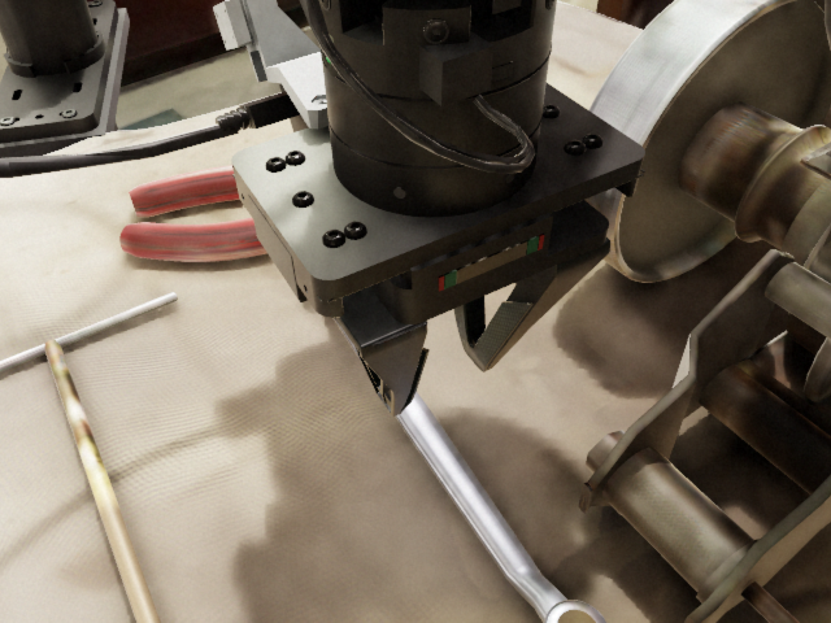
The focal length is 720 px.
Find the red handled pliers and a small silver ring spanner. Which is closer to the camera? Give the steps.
Red handled pliers: pixel (230, 247), depth ~ 36.0 cm
Small silver ring spanner: pixel (500, 540), depth ~ 24.7 cm
Comparison: 24.7 < 36.0
Closer: small silver ring spanner
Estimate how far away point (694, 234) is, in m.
0.35
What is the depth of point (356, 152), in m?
0.18
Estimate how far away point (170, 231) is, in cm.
36.5
